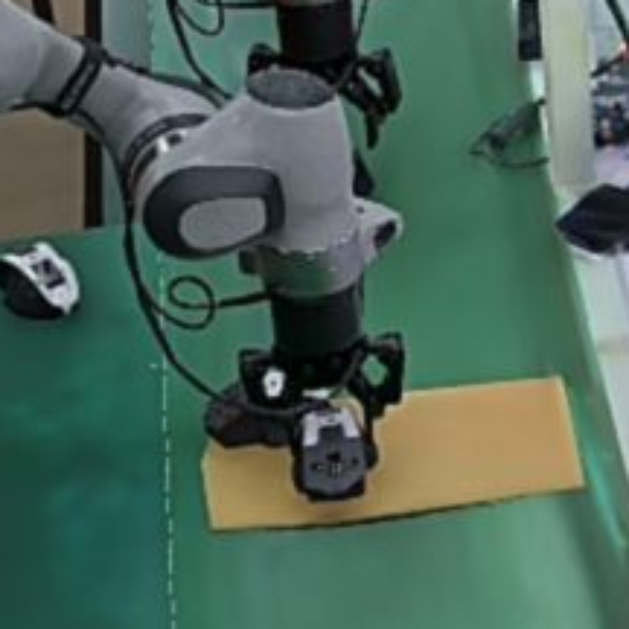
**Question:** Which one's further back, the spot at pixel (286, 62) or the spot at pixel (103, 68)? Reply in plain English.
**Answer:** Between the spot at pixel (286, 62) and the spot at pixel (103, 68), the greater distance from the camera belongs to the spot at pixel (286, 62).

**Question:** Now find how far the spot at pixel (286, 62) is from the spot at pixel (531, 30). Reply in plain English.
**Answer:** Taking depth into account, the spot at pixel (531, 30) and the spot at pixel (286, 62) are 1.2 feet apart.

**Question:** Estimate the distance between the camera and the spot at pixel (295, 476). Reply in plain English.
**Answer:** The estimated depth of the spot at pixel (295, 476) from the camera is 7.7 feet.

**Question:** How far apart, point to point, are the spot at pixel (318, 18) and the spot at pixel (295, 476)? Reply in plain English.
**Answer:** The 3D distance between the spot at pixel (318, 18) and the spot at pixel (295, 476) comes to 1.7 feet.

